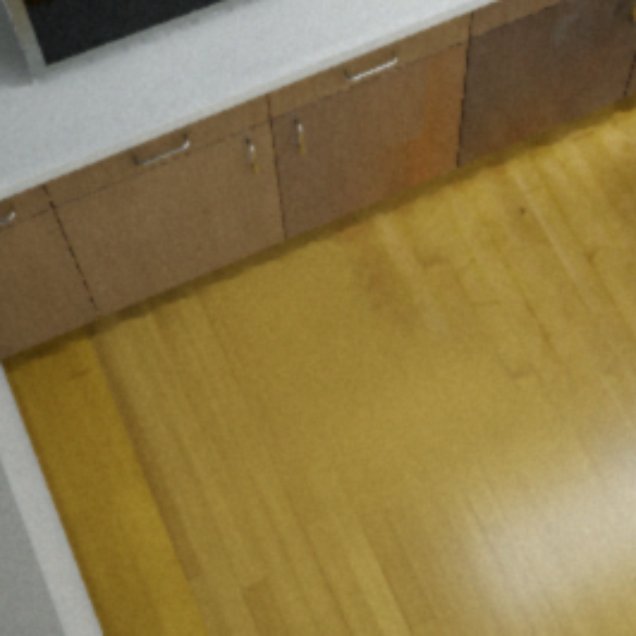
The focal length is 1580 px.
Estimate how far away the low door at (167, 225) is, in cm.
321.1
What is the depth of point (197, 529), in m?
3.36
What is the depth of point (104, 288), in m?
3.35
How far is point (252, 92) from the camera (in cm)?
286.4
